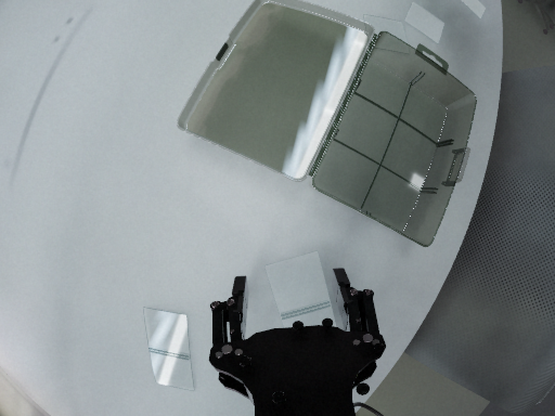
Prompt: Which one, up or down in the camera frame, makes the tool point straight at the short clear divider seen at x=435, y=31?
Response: up

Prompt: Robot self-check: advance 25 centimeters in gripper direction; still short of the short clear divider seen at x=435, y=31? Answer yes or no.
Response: No

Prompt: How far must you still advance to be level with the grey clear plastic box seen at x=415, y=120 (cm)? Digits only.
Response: 9.7

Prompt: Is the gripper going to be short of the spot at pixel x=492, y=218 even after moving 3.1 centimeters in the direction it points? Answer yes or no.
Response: Yes

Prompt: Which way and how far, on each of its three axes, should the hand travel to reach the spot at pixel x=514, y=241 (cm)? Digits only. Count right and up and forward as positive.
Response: (+27.3, +0.1, +2.2)

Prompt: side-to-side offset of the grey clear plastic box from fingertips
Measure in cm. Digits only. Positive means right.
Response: +13.6

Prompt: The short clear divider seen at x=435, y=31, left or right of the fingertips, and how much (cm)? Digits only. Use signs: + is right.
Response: +19.1

